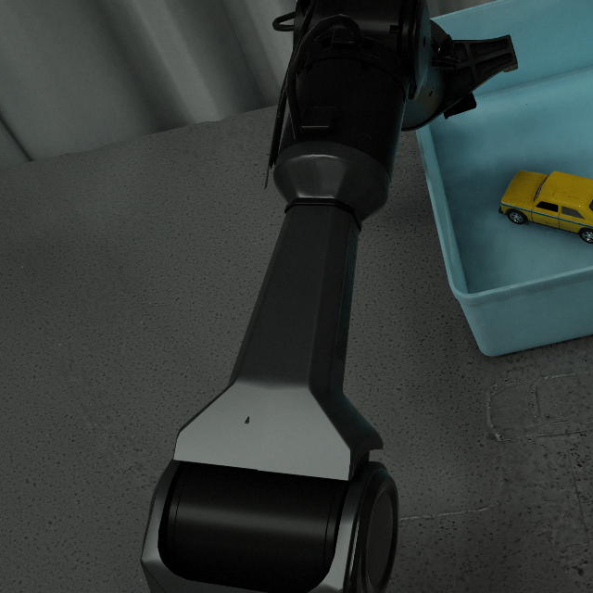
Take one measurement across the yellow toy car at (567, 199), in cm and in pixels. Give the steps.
Real size ~ 4.7 cm
Edge pixels: (560, 229), (574, 175)
Size in the image = sqrt((574 - 560)**2 + (229 - 175)**2) = 56 px
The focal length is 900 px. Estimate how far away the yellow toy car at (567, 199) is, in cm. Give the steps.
Depth = focal length * real size / size in the image = 900 * 4.7 / 56 = 75.5 cm
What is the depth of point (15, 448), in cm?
77.2
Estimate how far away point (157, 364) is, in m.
0.79
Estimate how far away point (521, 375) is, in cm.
69.9
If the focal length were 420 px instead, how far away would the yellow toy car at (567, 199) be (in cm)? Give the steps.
Depth = focal length * real size / size in the image = 420 * 4.7 / 56 = 35.2 cm
